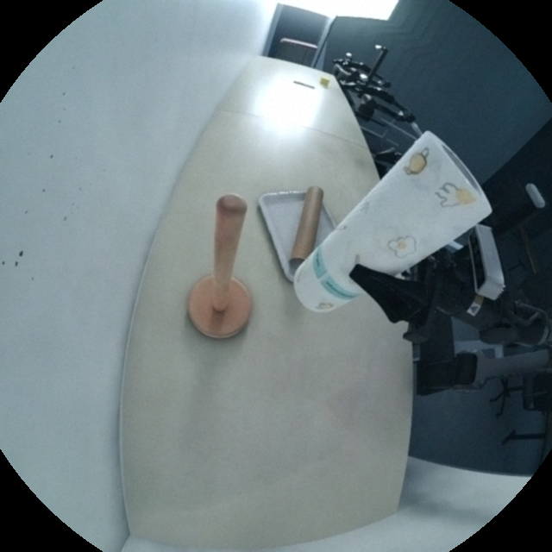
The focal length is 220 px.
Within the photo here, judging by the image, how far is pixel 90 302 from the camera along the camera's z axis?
23.8cm

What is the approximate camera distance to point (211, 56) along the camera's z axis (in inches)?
16.20

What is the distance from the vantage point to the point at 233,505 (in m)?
0.285

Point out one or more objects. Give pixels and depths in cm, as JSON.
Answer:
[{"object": "wooden paper towel holder", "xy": [218, 291], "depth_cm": 32.1}, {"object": "white paper towel roll", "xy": [369, 237], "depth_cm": 17.6}, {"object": "brown cardboard tube", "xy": [307, 233], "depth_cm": 51.1}]

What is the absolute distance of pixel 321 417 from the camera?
1.340ft

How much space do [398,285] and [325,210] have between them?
47.5 centimetres

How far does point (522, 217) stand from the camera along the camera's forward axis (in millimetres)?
276

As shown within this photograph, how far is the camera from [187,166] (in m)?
0.573

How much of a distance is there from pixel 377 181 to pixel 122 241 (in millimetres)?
867

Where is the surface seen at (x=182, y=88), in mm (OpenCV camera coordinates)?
(-210, -420, 347)

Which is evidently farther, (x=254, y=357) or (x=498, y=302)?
(x=254, y=357)

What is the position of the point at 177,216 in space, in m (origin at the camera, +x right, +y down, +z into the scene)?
(-0.244, -0.148, 0.504)

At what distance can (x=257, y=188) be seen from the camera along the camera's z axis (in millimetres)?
597

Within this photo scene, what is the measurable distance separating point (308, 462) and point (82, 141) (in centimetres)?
65.2

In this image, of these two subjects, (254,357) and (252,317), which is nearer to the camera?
(254,357)

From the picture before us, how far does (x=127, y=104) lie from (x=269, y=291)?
44.4cm

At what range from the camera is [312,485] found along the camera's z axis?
1.110 feet

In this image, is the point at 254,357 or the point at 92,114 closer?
the point at 92,114
